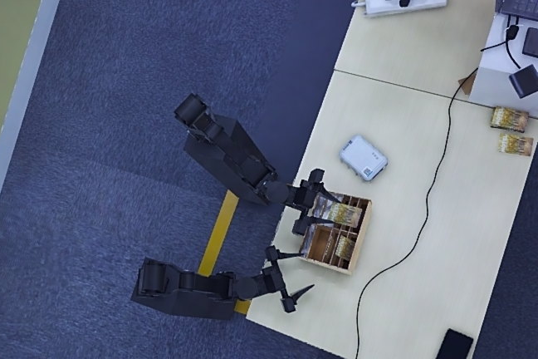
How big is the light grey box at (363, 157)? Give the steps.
True size ≈ 12.6 cm
Opposite edges: (347, 143), (379, 172)
Apparent size = √((379 − 347)² + (172 − 143)²) = 43 px
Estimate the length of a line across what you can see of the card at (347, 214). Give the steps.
True size ≈ 8.3 cm
Opposite edges: (330, 210), (359, 218)
Apparent size = √((359 − 330)² + (218 − 210)²) = 30 px
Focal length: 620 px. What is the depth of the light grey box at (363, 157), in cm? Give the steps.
Distance from the camera = focal length × true size ÷ apparent size = 620 × 12.6 ÷ 43 = 181.7 cm
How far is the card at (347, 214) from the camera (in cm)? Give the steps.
Distance from the camera = focal length × true size ÷ apparent size = 620 × 8.3 ÷ 30 = 171.5 cm
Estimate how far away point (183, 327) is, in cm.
258.6
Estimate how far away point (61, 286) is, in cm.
278.5
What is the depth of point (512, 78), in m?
1.500
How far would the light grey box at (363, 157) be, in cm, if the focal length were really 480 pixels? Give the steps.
Distance from the camera = focal length × true size ÷ apparent size = 480 × 12.6 ÷ 43 = 140.7 cm
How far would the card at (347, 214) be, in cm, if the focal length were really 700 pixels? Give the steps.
Distance from the camera = focal length × true size ÷ apparent size = 700 × 8.3 ÷ 30 = 193.7 cm
